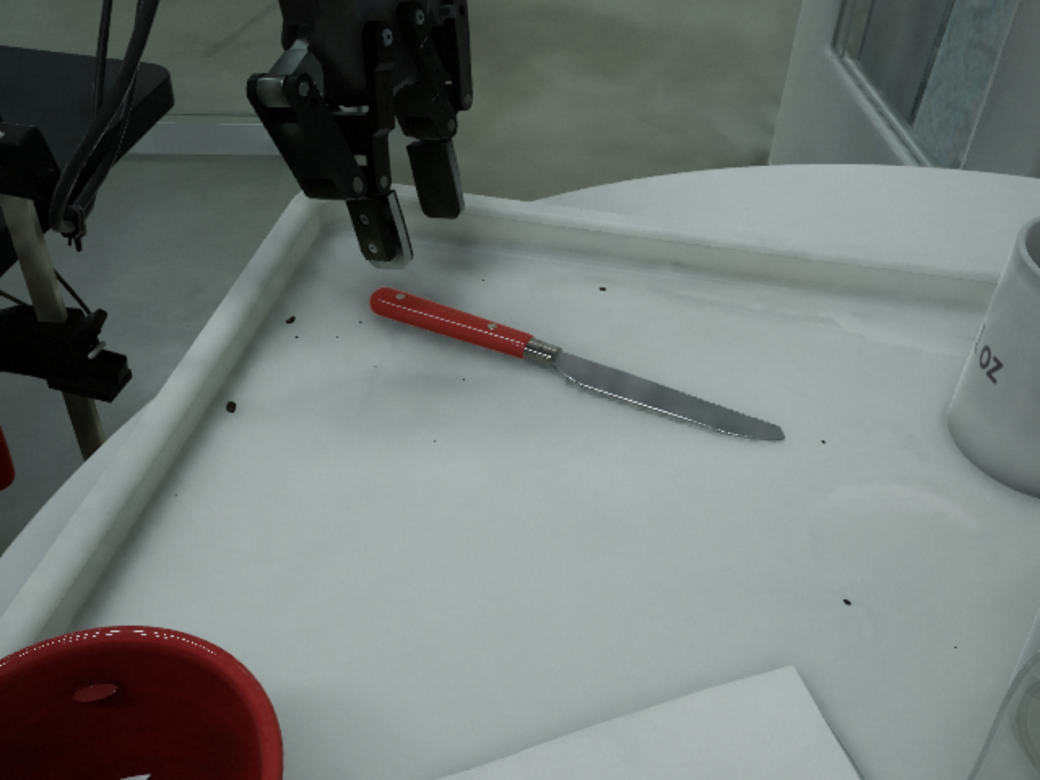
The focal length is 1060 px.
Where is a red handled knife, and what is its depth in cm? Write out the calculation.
Pixel: (389, 303)
Endpoints: (370, 295), (784, 439)
Apparent size = sqrt((784 - 370)^2 + (439 - 295)^2) = 438 px
Actual size: about 20.9 cm
Distance from the camera = focal length * actual size / apparent size = 1060 * 20.9 / 438 = 50.6 cm
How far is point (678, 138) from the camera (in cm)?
233.6
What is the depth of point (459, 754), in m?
0.34
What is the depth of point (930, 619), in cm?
39.6
